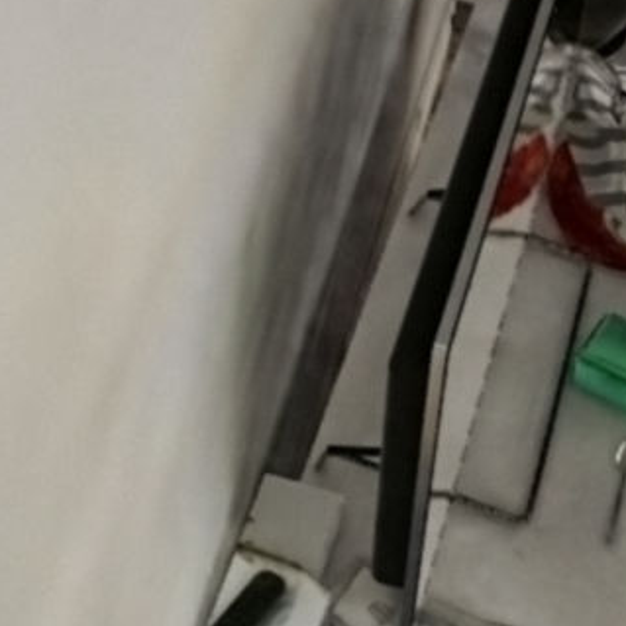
Between pixel <287, 97> and pixel <617, 621>, which is at greater depth?
(A) pixel <287, 97>
(B) pixel <617, 621>
Answer: B
Which has the larger distance to the camera, pixel <218, 391> or pixel <434, 132>?
(A) pixel <218, 391>
(B) pixel <434, 132>
Answer: B
I want to know how far the black television at <532, 103> is from pixel <218, 391>.
(A) 0.67 m
(B) 0.46 m
Answer: B
Do you think the black television at <532, 103> or pixel <142, 4> is closer to the camera?
(A) pixel <142, 4>
(B) the black television at <532, 103>
Answer: A
Along the viewing direction, how far away is pixel <44, 261>?
(A) 0.41 m
(B) 0.90 m
Answer: B
how far pixel <44, 261> from pixel <142, 4>
(A) 0.18 m
(B) 0.09 m
Answer: A
